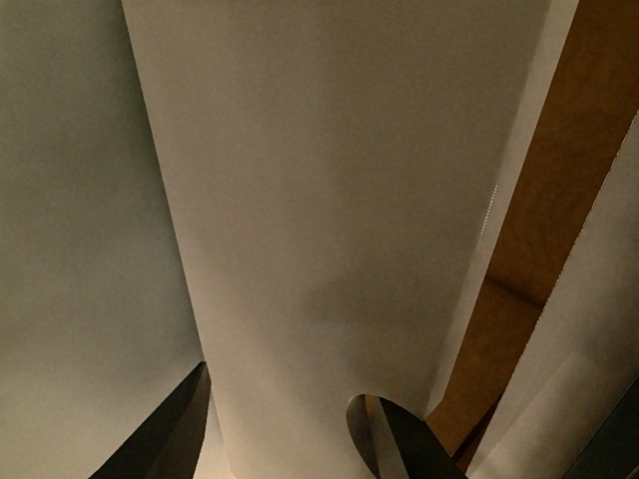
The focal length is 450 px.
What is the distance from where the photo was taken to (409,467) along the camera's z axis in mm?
89

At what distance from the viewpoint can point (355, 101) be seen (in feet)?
0.22

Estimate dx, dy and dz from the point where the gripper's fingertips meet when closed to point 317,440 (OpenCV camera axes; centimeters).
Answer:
(0.8, 2.7, 1.4)

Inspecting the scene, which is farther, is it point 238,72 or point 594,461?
point 594,461

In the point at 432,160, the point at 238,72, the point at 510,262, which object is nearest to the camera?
the point at 432,160

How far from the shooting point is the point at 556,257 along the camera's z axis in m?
0.32

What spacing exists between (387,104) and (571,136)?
26.0 centimetres

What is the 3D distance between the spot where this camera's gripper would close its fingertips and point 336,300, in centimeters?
4.0

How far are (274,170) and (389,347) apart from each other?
1.67 inches

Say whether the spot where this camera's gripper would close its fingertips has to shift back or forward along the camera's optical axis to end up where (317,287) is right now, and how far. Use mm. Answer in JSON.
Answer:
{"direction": "back", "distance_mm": 27}

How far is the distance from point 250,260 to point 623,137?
0.24 metres

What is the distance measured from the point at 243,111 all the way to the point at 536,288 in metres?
0.31

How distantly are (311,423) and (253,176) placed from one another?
81 millimetres

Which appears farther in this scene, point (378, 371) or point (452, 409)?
point (452, 409)

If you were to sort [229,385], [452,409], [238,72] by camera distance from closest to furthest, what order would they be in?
[238,72]
[229,385]
[452,409]

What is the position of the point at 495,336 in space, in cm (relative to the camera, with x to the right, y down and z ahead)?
(12.5, 6.9, 32.1)

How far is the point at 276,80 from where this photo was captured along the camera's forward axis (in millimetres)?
79

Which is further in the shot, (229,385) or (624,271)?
(229,385)

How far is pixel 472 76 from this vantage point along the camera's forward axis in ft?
0.17

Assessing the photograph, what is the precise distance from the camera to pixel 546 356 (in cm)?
13.6

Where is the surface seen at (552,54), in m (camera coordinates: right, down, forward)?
(0.026, -0.021, 0.050)

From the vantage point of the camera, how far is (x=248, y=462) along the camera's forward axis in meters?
0.22

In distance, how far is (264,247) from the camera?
10.9 cm

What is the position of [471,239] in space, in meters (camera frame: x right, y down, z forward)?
(0.021, 0.000, 0.064)

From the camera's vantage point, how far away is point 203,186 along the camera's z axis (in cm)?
11.9

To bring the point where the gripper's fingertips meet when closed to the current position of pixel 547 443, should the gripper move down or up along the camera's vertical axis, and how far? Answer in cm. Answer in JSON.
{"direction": "down", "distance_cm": 3.2}

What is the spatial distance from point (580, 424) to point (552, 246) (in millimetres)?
204
